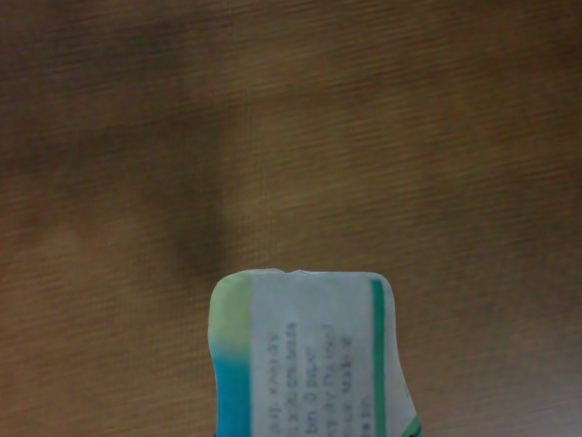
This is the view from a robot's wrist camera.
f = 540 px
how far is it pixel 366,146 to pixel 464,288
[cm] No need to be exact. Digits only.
7
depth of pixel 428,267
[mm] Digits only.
211
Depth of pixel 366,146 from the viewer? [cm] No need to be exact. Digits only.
22
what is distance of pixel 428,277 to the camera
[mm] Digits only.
210
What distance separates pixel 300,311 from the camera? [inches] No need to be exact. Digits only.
3
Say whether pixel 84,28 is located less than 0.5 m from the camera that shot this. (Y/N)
Y.
